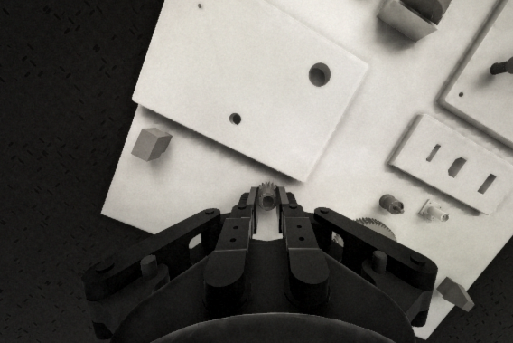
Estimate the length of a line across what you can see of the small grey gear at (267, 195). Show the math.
True size ≈ 2.4 cm
Edge pixels: (267, 183), (267, 210)
Size in the image = 210 − 183 = 27 px
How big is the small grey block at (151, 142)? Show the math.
True size ≈ 2.6 cm
Edge pixels: (143, 160), (158, 129)
Size in the image = √((158 − 143)² + (160 − 129)²) = 34 px
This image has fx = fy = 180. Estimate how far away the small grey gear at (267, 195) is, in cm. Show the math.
Distance from the camera = focal length × true size ÷ size in the image = 180 × 2.4 ÷ 27 = 16.0 cm
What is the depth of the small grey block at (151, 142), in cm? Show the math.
Distance from the camera = focal length × true size ÷ size in the image = 180 × 2.6 ÷ 34 = 13.8 cm
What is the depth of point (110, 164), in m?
0.168
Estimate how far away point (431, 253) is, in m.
0.195
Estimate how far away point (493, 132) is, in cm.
16.2
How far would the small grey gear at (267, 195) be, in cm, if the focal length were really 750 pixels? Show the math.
Distance from the camera = focal length × true size ÷ size in the image = 750 × 2.4 ÷ 27 = 66.7 cm
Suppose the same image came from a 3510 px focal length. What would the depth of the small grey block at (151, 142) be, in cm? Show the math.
Distance from the camera = focal length × true size ÷ size in the image = 3510 × 2.6 ÷ 34 = 268.4 cm
